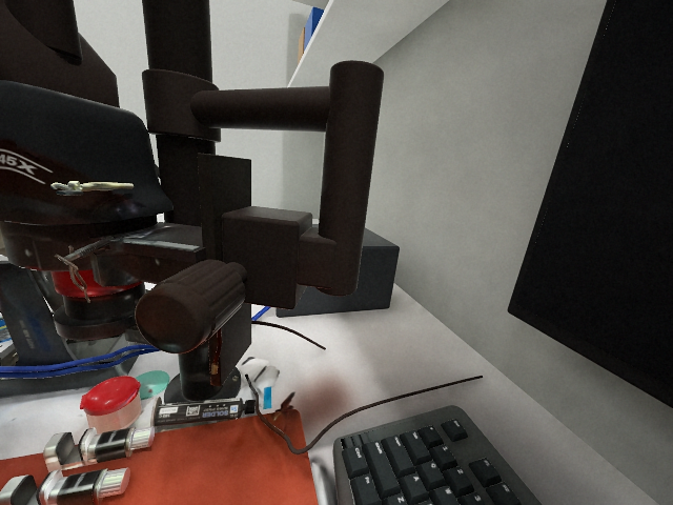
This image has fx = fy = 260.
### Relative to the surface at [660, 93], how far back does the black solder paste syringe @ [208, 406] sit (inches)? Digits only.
2.8

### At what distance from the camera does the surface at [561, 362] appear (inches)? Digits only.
12.1

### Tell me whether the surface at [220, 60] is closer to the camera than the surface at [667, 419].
no

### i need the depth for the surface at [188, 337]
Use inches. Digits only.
4.7

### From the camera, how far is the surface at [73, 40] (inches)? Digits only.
6.4

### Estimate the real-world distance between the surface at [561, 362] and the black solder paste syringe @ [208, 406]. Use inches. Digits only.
15.4

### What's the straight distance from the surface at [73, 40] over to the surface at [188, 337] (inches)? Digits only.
7.9

